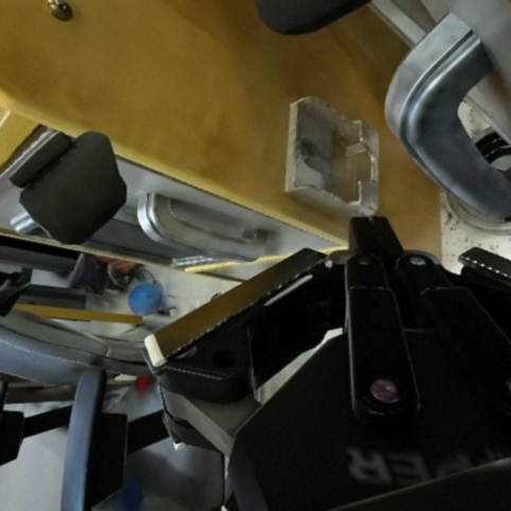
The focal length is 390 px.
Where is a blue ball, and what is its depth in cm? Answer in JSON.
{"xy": [138, 297], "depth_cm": 184.3}
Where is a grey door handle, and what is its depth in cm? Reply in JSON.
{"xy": [510, 45], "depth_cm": 8.0}
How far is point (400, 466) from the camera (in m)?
0.066
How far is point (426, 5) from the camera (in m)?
0.120
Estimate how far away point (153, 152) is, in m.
0.196
